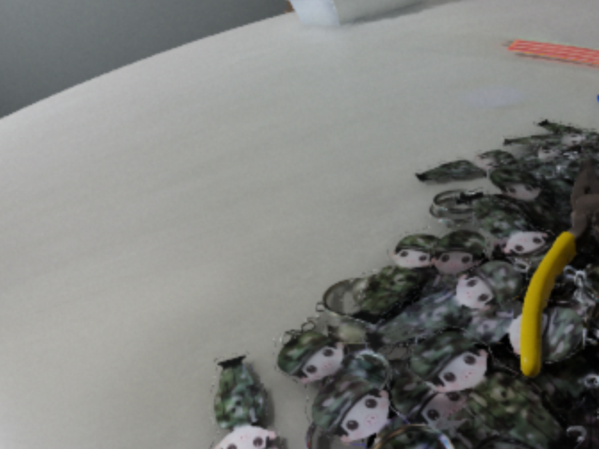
How far is point column 542, row 114 away from point column 352, row 157? Measure in centimeters. Number only. 13.2
For the log: distance between point column 204, row 367 and point column 166, row 207? Measure in centimeters. Number only. 14.8
Point column 352, row 157 and point column 82, row 433: which one is nearer to the camera? point column 82, row 433
Point column 569, row 168 is how far from the camera? Measure in centimeters. Number only. 22.5
Can you tell how much farther the camera is from point column 166, row 207 than from point column 343, row 330? Measure in centimeters. Number only. 12.8
From the camera, how far is point column 542, row 114? Measure in centimeters. Number only. 31.7
